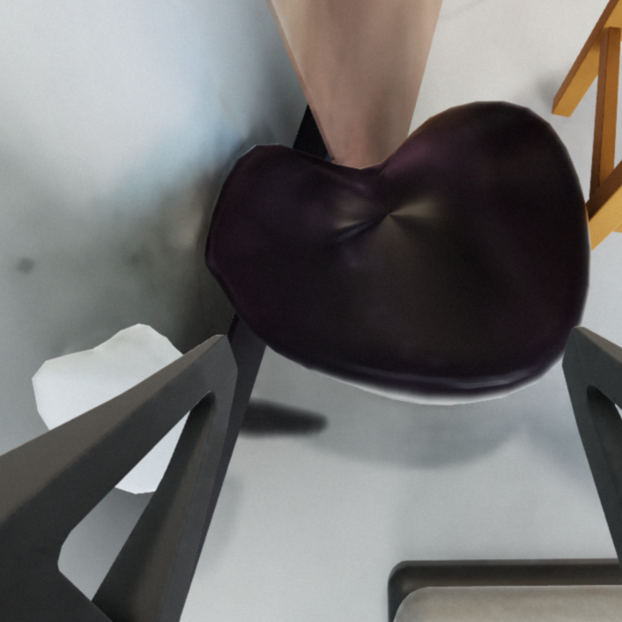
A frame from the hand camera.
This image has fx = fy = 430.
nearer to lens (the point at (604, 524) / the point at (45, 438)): point at (45, 438)
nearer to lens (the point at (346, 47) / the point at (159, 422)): point at (159, 422)
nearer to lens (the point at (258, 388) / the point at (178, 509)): point at (178, 509)
